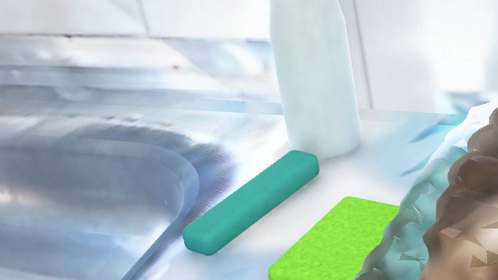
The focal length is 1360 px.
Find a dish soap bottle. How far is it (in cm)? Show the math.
Location: (332, 100)
Opposite edges: (272, 51), (347, 40)
Size in pixels = √((347 - 272)² + (51 - 40)²) = 76 px
True size ≈ 6.1 cm
Depth = focal length × true size / size in pixels = 1360 × 6.1 / 76 = 109.2 cm
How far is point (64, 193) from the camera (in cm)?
123.9
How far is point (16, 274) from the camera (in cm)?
124.1
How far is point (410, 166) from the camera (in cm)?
109.6
